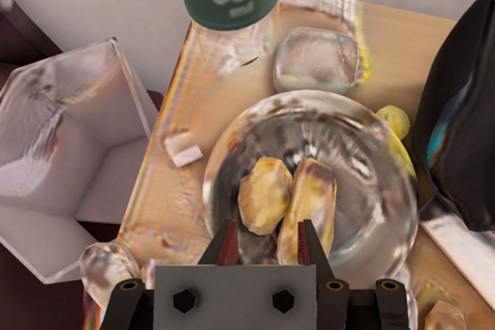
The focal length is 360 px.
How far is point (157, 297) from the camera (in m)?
0.060
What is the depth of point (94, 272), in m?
0.235
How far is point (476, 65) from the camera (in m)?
0.193
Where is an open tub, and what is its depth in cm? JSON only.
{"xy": [86, 139], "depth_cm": 44.6}
